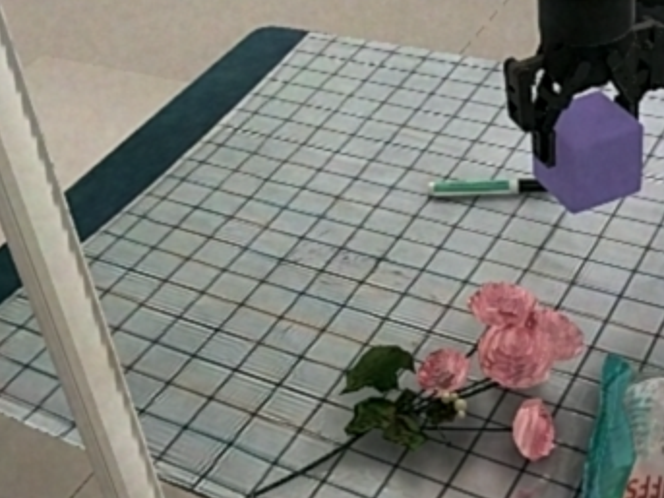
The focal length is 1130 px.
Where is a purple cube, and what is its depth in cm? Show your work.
Pixel: (595, 146)
Edge pixels: (558, 201), (631, 116)
Span in the image = √((631 - 558)² + (201 - 116)²) = 112 px
True span ≈ 9.3 cm
Distance = focal length × true span / span in the image = 1130 × 9.3 / 112 = 93.8 cm
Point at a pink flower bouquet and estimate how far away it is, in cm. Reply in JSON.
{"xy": [515, 345], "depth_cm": 90.9}
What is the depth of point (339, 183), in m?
1.269
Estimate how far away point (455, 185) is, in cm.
121.2
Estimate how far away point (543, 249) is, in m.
1.131
